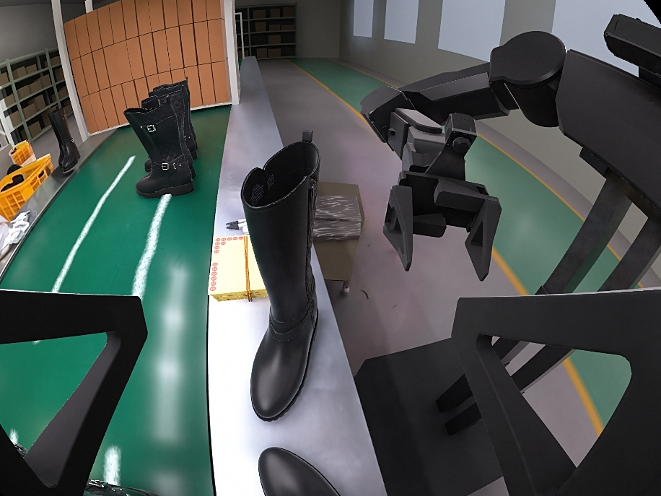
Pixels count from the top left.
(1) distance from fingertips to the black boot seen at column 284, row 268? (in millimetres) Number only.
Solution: 225
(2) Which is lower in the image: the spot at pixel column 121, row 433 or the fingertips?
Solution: the spot at pixel column 121, row 433
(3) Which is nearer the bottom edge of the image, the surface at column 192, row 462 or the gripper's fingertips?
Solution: the surface at column 192, row 462
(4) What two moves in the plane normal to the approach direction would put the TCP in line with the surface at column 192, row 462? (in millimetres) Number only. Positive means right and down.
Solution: [-183, +363]
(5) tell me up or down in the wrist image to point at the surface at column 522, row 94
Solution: up
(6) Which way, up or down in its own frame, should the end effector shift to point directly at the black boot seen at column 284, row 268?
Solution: down
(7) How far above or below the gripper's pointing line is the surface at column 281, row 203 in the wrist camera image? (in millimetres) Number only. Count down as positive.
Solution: -24
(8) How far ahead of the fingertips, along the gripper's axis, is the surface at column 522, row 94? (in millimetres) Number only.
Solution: 261
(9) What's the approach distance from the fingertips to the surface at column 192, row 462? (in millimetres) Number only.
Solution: 191
